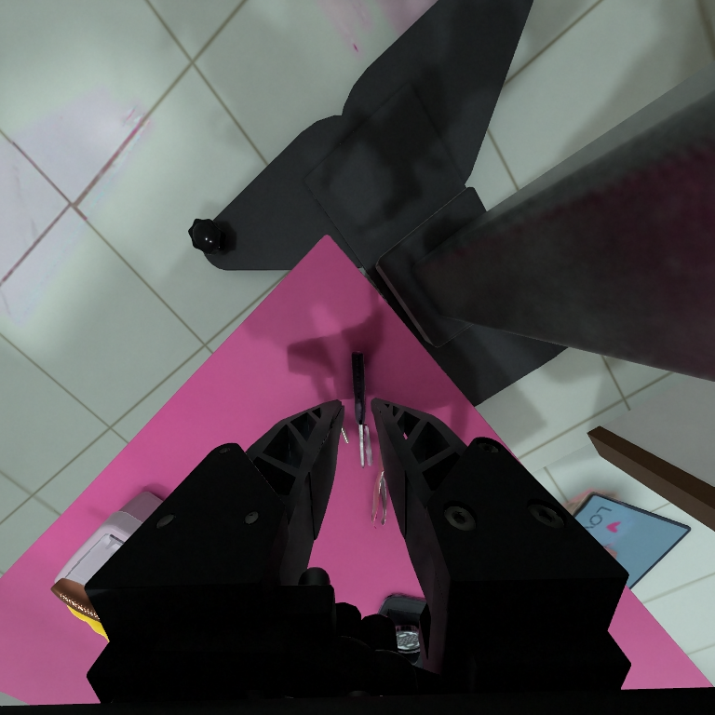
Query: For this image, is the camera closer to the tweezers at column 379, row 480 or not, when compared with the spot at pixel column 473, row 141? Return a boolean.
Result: True
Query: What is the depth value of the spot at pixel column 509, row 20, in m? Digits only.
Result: 0.396
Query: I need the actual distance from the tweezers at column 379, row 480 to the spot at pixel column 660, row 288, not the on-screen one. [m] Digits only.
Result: 0.172
